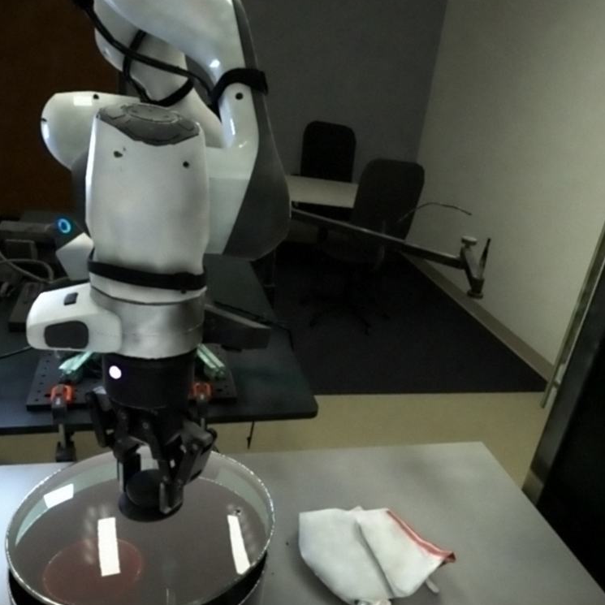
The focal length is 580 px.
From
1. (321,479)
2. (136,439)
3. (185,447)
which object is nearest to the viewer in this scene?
(185,447)

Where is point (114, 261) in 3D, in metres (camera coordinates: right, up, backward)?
(-0.136, 0.027, -0.461)

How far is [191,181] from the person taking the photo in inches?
17.66

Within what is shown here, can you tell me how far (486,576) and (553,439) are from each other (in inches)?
12.58

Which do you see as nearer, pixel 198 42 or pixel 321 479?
pixel 198 42

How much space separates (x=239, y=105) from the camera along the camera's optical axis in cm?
57.5

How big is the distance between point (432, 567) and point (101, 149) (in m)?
0.573

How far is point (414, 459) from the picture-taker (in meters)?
0.964

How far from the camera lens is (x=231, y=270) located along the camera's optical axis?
163.5 centimetres

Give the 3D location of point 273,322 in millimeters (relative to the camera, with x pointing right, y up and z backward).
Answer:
(-59, -49, -1297)

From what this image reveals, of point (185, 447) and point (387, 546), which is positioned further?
point (387, 546)

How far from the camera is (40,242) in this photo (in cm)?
140.8

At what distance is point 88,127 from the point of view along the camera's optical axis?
0.884 metres

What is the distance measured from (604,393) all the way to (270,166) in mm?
625

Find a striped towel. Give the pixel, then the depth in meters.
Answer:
(395, 561), 0.698 meters

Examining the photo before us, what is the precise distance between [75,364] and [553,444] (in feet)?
2.660

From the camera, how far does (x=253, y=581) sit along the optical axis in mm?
662

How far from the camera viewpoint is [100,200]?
0.446 meters
